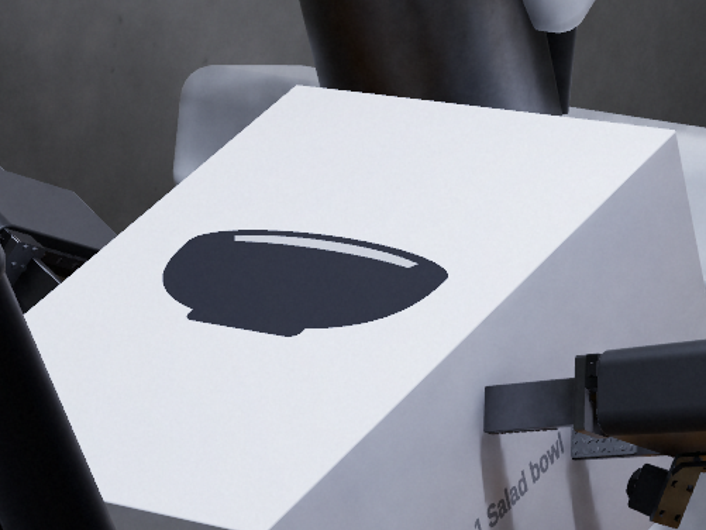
The scene depth at point (422,61) is 7.5 feet.
Of point (144,289) and point (121,164), the more remote from the camera is point (121,164).
The vector from point (261,415) to point (422,61) has a length of 2.0 feet.
The scene depth at point (178,471) is 5.5 feet.
